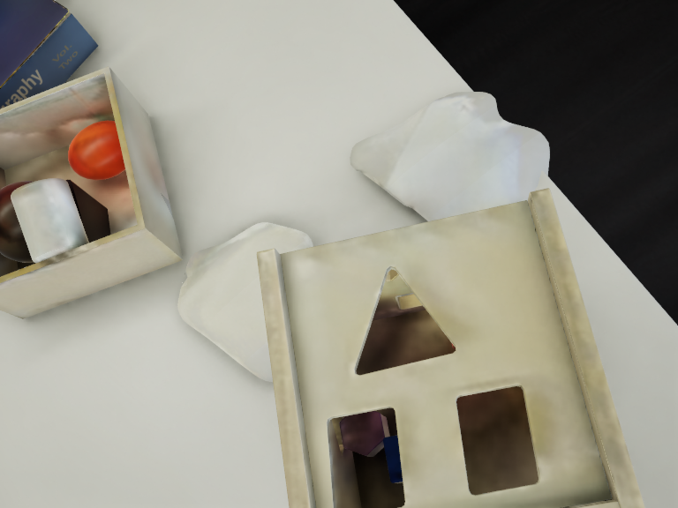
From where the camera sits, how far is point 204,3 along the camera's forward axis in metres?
0.541

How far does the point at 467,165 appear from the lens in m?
0.445

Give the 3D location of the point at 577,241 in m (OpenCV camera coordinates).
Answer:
(0.149, -0.008, 0.428)

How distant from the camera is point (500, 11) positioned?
136.2 cm

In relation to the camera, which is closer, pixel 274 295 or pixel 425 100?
pixel 274 295

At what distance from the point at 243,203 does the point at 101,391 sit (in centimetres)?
15.7

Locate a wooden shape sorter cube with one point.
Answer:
(566, 278)

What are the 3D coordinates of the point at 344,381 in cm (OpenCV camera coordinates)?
(0.2, 5.5, 29.4)

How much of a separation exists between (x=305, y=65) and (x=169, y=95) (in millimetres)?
106

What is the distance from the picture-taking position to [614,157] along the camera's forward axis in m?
1.224

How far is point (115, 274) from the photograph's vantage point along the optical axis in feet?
1.509

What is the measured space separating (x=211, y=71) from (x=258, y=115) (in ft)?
0.185

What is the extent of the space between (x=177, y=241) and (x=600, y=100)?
1028mm

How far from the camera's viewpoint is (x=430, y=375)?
0.945ft

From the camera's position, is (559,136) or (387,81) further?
(559,136)

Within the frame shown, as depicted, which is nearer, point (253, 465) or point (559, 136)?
point (253, 465)

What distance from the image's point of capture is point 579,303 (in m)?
0.279

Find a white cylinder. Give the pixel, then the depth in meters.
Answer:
(41, 229), 0.412 meters

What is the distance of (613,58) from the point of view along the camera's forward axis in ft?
4.218
